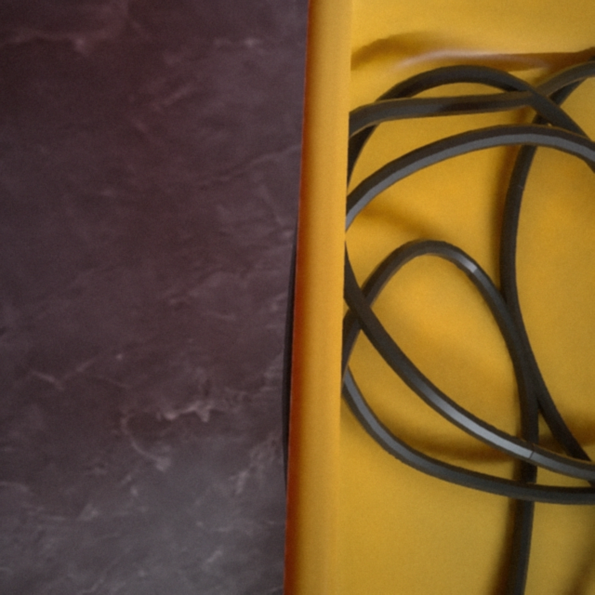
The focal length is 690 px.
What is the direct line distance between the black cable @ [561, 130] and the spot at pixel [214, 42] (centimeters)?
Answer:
About 22.3cm.
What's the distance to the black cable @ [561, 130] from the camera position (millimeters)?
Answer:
Approximately 120mm.
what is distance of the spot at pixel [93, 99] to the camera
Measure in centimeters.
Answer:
Roughly 29.5cm.
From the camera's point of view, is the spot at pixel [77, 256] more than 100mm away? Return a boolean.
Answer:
true
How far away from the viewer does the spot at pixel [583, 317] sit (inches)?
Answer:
The camera is 6.2in from the spot at pixel [583, 317].
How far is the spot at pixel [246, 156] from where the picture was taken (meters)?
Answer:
I'd estimate 0.303m.
